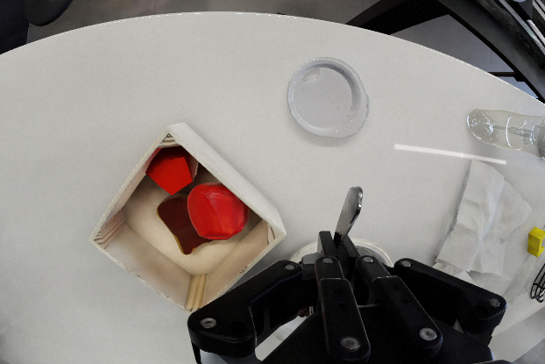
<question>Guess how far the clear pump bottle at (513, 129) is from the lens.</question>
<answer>roughly 9 inches</answer>
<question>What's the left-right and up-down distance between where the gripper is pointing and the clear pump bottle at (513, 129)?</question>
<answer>right by 9 inches / up by 4 inches</answer>
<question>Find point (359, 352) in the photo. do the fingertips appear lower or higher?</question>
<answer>higher</answer>
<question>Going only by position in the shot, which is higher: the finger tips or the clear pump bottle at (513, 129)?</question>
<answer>the clear pump bottle at (513, 129)</answer>
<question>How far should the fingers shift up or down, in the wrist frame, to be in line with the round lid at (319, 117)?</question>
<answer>up by 3 inches</answer>
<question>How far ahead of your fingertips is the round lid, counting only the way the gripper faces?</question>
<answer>roughly 5 inches</answer>
